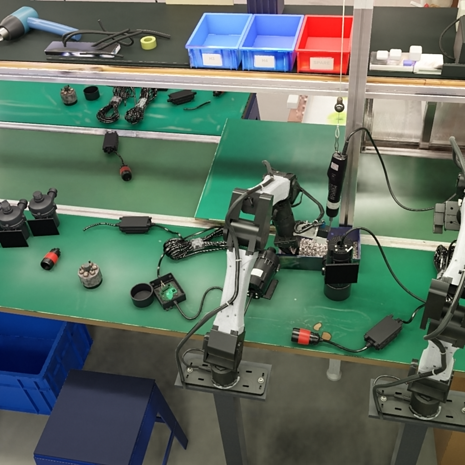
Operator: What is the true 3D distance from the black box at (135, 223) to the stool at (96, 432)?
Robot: 0.62 meters
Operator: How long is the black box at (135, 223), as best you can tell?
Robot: 0.12 meters
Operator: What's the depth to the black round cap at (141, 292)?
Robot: 1.64 meters
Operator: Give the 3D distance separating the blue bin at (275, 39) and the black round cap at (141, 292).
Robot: 0.78 meters
